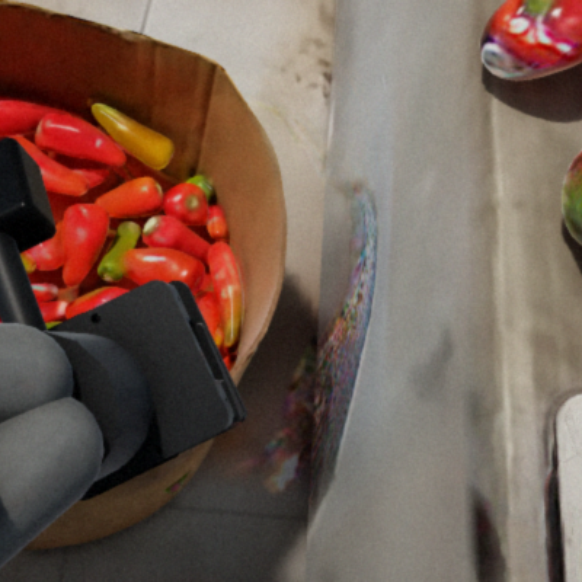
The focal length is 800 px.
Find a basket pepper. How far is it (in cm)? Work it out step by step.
Location: (157, 150)
Edge pixels: (94, 117), (171, 159)
Size in the image = √((171 - 94)² + (159 - 117)²) = 88 px
Physical size ≈ 7.7 cm
Distance from the camera = focal length · physical size / size in the image = 800 · 7.7 / 88 = 70.0 cm
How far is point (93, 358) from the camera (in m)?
0.266
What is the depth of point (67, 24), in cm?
63.8
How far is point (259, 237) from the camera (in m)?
0.671
